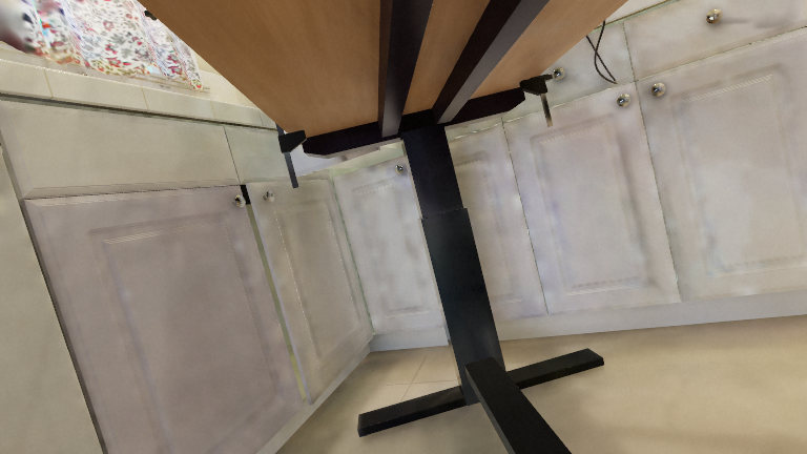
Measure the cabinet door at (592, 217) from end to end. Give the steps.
Real size ≈ 59.3 cm
Endpoints: (569, 103), (612, 308)
Apparent size = sqrt((612 - 569)^2 + (308 - 103)^2) = 209 px
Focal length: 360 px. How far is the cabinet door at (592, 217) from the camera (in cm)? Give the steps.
Distance = focal length * real size / apparent size = 360 * 59.3 / 209 = 102.1 cm
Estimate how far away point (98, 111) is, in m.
0.660
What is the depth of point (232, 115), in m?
0.925
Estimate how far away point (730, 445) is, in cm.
62.7
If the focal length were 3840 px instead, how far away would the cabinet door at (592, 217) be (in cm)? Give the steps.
Distance = focal length * real size / apparent size = 3840 * 59.3 / 209 = 1089.5 cm
